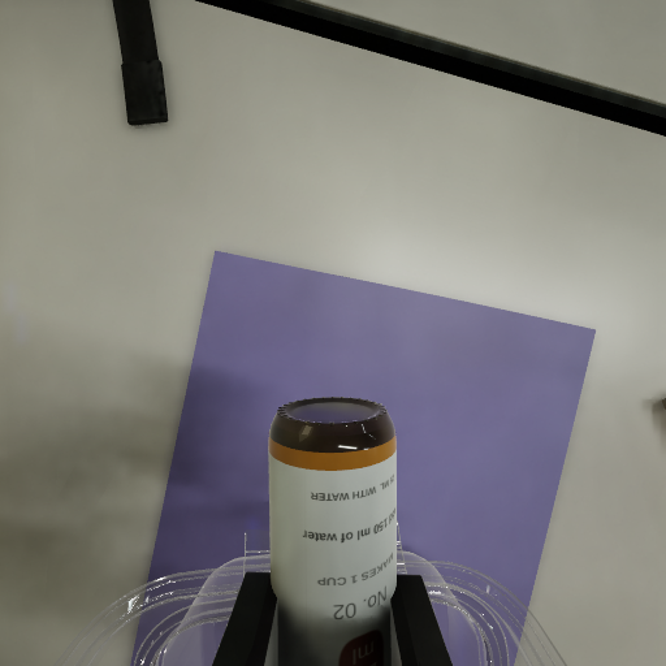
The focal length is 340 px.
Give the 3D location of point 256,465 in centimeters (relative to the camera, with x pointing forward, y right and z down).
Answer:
(22.9, -5.1, 8.9)

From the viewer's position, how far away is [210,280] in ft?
0.737

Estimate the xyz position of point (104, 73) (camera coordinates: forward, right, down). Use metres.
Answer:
(0.223, -0.149, -0.170)

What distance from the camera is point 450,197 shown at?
0.745ft

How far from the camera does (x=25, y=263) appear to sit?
0.744 feet

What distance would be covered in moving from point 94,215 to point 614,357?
36.1 centimetres

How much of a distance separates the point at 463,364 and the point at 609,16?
0.247 meters

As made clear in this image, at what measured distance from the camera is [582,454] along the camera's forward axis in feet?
0.764

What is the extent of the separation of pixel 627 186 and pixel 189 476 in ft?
1.152

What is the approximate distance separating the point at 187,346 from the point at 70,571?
0.572ft

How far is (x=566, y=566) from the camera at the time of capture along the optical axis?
9.26 inches

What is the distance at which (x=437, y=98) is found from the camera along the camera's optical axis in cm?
22.5

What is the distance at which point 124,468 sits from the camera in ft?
0.759

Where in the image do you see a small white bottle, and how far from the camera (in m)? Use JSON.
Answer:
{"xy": [320, 615], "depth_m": 0.054}

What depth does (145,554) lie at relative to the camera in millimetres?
233
